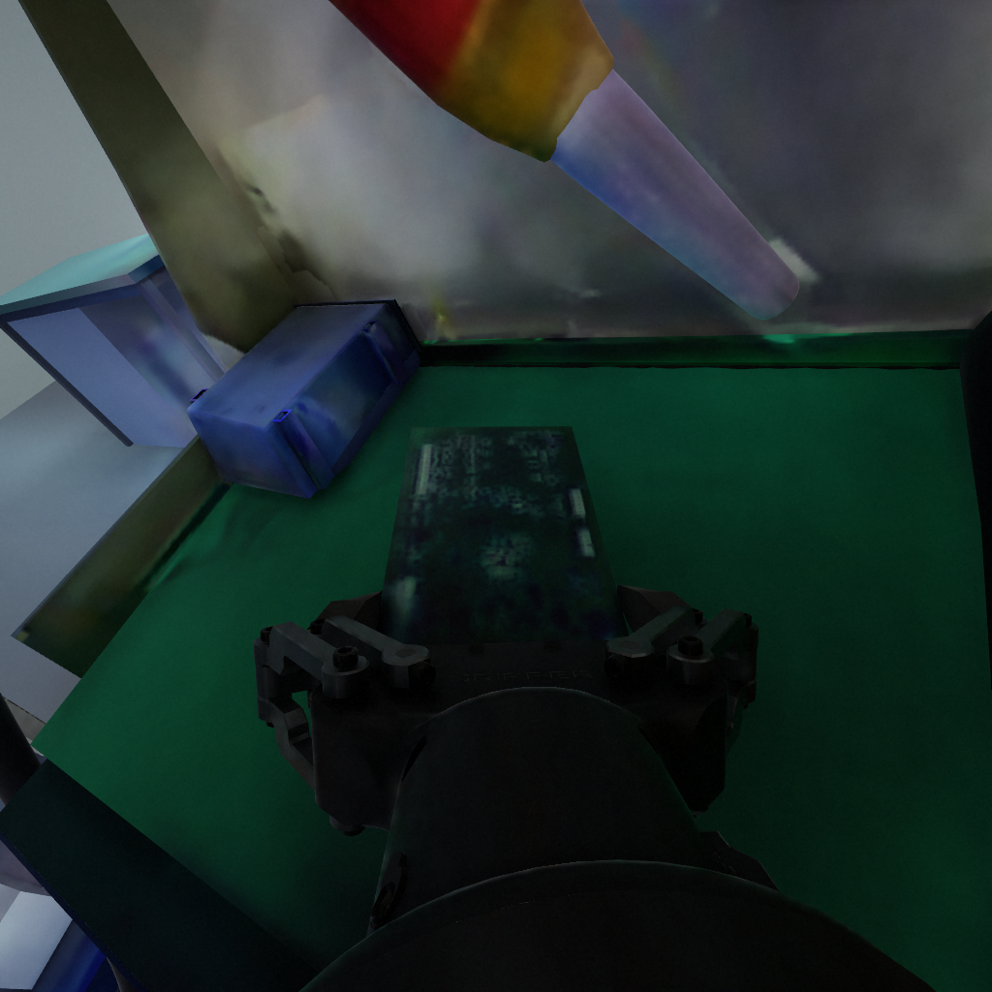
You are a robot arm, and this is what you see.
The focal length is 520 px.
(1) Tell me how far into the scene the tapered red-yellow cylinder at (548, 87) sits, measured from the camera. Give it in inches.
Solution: 8.4 inches.
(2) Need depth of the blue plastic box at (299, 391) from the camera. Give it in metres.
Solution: 0.423 metres.
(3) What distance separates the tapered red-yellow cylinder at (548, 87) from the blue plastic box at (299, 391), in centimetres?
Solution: 29.1 centimetres.
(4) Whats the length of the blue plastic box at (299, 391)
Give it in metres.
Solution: 0.232 metres.
